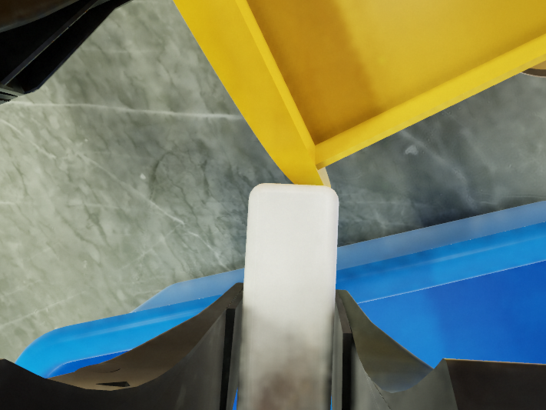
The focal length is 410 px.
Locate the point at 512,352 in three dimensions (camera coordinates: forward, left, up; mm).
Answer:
(326, -202, -124)

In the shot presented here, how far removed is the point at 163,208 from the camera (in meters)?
0.329

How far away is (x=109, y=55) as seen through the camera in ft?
1.001

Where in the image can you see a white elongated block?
(304,282)

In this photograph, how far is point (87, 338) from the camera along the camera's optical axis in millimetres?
212

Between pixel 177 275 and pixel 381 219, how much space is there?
17.0 centimetres

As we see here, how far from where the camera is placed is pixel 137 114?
31.3 cm

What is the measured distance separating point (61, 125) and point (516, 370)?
0.345 m

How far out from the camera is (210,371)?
106 millimetres

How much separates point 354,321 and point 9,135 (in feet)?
1.044

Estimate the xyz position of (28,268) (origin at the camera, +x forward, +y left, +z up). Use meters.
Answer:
(0.352, 0.195, -0.050)

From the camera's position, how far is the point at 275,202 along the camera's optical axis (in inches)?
4.86

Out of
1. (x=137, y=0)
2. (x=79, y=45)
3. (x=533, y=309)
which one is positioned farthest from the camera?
(x=533, y=309)

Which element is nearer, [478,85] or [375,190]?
[478,85]

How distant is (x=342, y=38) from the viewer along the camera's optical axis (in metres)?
0.192

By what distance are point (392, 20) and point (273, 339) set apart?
15.4 centimetres

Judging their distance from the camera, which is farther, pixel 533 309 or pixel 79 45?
pixel 533 309

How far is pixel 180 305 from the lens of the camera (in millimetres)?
209
